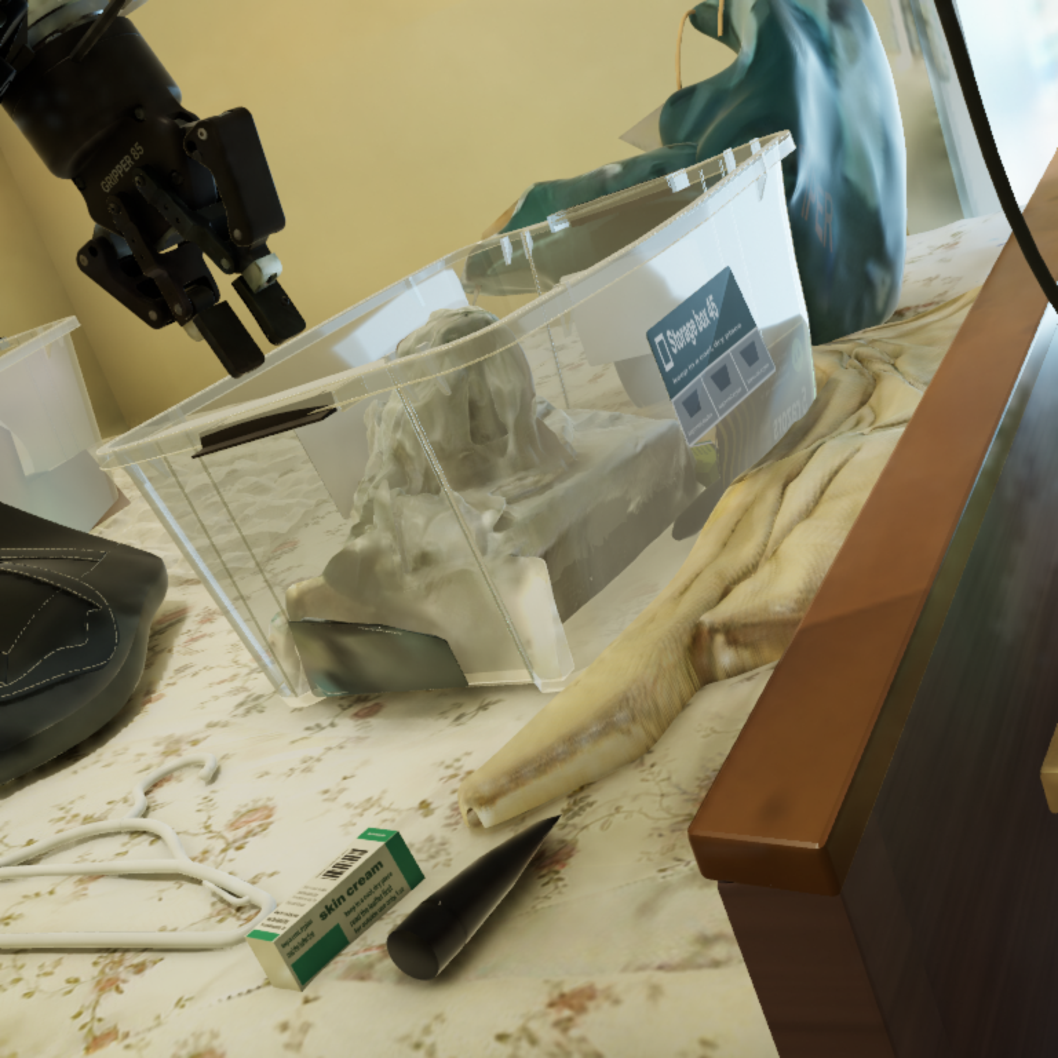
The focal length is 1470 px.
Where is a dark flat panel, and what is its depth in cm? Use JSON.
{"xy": [340, 655], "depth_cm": 108.4}
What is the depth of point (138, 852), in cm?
102.0
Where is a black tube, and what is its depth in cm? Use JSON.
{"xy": [413, 937], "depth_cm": 73.6}
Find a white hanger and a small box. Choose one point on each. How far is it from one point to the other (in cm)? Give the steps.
White hanger: at (211, 875), depth ≈ 92.7 cm
Small box: at (310, 926), depth ≈ 79.2 cm
Difference in the image plane ≈ 8.3 cm
Depth difference = 92.7 − 79.2 = 13.5 cm
Total distance = √(difference in the image plane² + depth difference²) = √(8.3² + 13.5²) = 15.8 cm
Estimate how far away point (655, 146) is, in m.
1.658
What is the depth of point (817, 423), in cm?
121.8
